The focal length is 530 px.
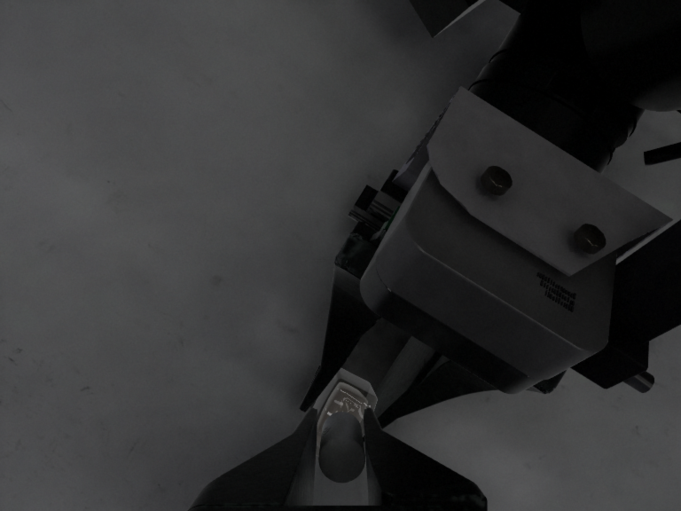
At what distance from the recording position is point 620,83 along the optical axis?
5.98 inches

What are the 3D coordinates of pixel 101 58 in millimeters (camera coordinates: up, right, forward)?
(96, -117, 258)

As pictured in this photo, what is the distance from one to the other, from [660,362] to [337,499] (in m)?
0.168

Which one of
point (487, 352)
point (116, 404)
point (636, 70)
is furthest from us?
point (116, 404)

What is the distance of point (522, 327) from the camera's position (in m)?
0.091

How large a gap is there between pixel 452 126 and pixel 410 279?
3.3 centimetres

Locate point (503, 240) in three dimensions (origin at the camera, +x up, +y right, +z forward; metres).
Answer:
(0.003, 0.030, 0.097)

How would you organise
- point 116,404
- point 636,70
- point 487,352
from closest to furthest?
1. point 487,352
2. point 636,70
3. point 116,404

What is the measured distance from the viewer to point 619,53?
0.472ft

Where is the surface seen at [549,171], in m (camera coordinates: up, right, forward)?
(0.017, 0.043, 0.108)

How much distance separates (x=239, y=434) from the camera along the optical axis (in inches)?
9.84

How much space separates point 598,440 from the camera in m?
0.253

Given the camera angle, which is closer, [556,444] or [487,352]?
[487,352]

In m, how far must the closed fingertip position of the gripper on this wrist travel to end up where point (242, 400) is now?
0.075

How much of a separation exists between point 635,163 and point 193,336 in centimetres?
23.0

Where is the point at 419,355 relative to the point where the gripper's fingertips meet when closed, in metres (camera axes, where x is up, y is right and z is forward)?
(0.031, 0.032, 0.022)

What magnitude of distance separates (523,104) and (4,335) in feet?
0.813

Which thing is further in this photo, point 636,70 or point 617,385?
point 617,385

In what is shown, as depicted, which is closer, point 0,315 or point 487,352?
point 487,352

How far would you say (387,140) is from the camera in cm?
25.9

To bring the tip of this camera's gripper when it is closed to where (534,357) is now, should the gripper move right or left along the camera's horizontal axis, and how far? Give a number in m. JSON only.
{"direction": "right", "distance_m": 0.034}

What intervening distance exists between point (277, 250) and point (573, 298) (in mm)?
176

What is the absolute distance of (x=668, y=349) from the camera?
255 mm

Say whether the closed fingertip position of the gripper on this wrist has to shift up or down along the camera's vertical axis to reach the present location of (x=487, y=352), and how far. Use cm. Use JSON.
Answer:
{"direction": "up", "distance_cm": 5.3}

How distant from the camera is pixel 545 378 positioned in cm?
9.9

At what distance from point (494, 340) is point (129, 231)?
206mm

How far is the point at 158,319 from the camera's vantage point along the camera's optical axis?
0.252 metres
